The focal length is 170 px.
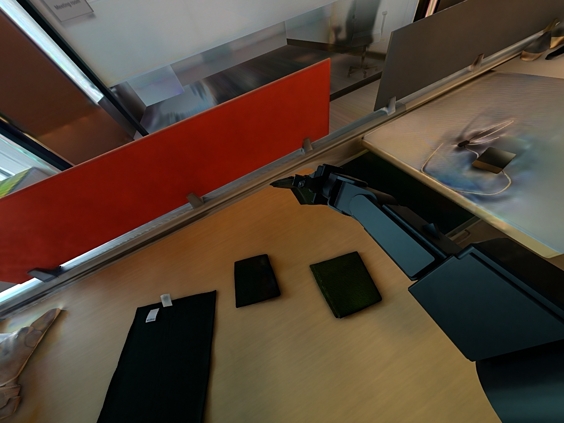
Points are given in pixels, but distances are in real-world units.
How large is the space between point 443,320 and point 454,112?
1178 mm

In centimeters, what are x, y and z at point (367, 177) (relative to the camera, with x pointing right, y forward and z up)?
(45.4, 87.9, 18.1)

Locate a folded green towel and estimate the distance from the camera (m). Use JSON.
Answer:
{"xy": [336, 274], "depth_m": 0.525}

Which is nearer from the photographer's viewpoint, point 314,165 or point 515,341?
point 515,341

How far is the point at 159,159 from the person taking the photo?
0.602 meters

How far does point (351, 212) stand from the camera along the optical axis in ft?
1.007

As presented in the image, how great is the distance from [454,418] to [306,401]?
301mm

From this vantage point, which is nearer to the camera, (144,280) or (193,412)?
(193,412)

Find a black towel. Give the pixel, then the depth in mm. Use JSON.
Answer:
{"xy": [160, 384], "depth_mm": 463}

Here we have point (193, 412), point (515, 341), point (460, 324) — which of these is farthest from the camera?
point (193, 412)

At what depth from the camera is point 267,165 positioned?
33.78 inches

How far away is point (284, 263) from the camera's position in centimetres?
59.4

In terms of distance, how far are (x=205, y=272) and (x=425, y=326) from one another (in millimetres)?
697

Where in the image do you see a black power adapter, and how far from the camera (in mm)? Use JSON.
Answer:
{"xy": [484, 161], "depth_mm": 626}

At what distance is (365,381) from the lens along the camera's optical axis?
39.3 cm

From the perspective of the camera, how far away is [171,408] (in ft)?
1.415

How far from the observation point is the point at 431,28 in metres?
0.717

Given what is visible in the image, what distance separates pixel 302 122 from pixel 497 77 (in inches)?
48.74

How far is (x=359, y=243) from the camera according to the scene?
0.582 m

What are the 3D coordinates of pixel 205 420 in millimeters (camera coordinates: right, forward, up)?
(-187, 409, -515)
